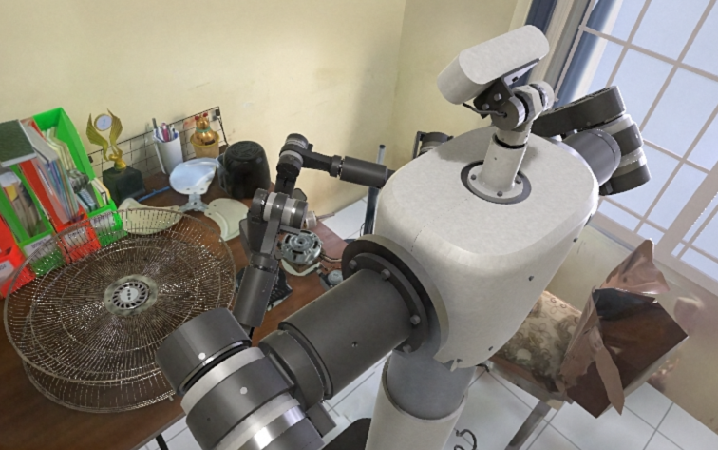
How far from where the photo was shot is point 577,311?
5.403 feet

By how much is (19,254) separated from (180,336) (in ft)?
3.02

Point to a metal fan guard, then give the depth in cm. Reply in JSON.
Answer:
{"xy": [114, 309], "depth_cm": 109.9}

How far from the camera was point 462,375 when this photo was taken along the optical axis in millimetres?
853

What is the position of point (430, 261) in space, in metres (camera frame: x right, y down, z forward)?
(0.083, 0.042, 0.571)

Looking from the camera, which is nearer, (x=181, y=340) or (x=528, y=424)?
(x=181, y=340)

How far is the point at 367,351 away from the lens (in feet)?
1.78

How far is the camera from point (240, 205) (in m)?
1.47

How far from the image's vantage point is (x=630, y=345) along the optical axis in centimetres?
122.4

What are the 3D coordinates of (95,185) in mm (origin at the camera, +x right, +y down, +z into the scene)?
(-702, -103, 1280)

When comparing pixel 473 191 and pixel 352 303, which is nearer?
pixel 352 303

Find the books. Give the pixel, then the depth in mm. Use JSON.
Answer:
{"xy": [52, 171], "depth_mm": 1132}

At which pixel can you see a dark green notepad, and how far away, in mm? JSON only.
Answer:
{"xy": [12, 137], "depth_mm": 1147}

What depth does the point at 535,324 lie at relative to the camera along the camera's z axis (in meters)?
1.58

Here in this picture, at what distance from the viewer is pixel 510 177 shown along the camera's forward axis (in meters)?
0.62

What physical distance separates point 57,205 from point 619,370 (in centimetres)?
150.1

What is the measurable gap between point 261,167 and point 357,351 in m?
1.03

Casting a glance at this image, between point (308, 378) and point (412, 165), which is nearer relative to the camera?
point (308, 378)

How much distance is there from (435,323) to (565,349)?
3.735 feet

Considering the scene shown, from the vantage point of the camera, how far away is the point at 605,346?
1222 mm
